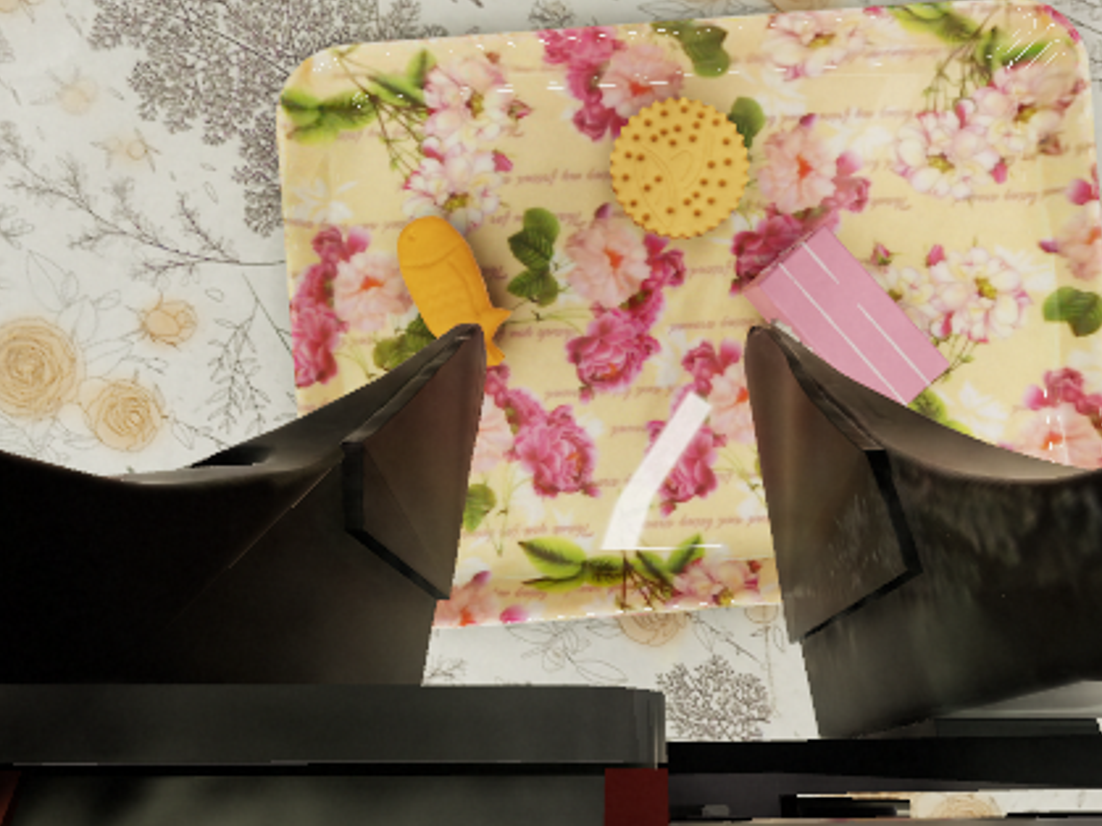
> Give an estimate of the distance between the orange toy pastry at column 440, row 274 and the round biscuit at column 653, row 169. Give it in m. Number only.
0.087
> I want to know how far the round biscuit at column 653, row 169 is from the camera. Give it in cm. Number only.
24.8
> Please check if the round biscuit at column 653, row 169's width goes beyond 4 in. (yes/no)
No.
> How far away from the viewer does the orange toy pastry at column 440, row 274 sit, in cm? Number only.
24.1
